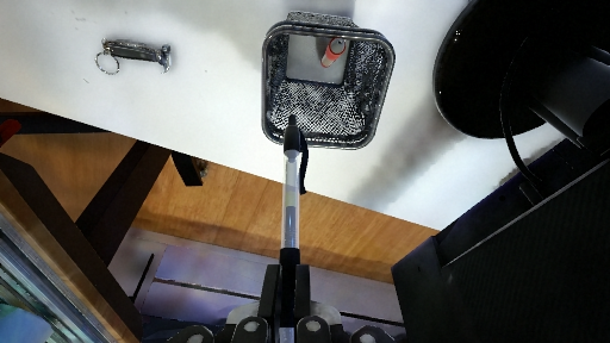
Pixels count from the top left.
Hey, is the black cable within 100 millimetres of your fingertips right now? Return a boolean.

false

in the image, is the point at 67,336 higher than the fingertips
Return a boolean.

false

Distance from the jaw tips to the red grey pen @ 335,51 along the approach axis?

87 millimetres

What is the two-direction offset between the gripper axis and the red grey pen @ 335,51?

right: 29 millimetres; up: 117 millimetres

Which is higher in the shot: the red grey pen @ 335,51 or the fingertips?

the red grey pen @ 335,51

